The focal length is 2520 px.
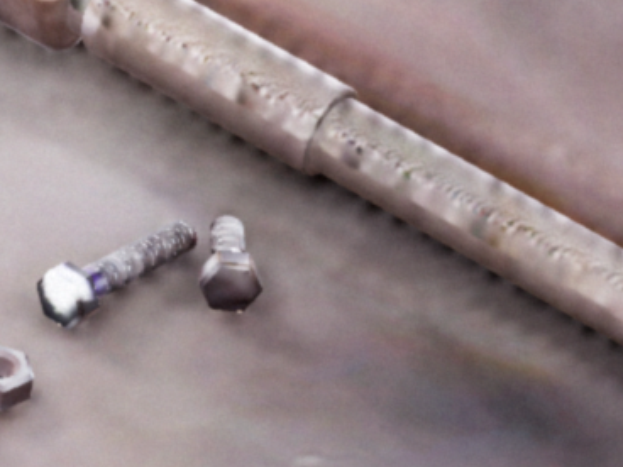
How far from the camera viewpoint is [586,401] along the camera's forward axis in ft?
1.30

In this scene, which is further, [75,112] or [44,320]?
[75,112]

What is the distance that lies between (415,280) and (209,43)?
0.05 metres

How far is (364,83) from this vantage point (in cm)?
45.1

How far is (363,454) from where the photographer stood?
37.6 cm

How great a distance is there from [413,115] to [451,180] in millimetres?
39

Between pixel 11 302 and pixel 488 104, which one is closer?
pixel 11 302

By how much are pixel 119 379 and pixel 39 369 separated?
12 millimetres

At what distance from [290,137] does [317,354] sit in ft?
0.14

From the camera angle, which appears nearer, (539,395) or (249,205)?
(539,395)

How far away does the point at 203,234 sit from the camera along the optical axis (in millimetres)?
416

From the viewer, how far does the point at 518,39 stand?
0.43 meters

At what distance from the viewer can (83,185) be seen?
422 millimetres

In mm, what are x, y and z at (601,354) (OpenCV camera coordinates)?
(47, 20, 407)

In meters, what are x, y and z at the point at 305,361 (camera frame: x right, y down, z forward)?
(-0.001, 0.020, 0.393)

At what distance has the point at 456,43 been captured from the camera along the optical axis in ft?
1.44

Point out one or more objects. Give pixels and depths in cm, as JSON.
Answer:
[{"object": "steel bolt", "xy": [237, 286], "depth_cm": 39.7}]

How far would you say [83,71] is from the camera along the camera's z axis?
17.77 inches
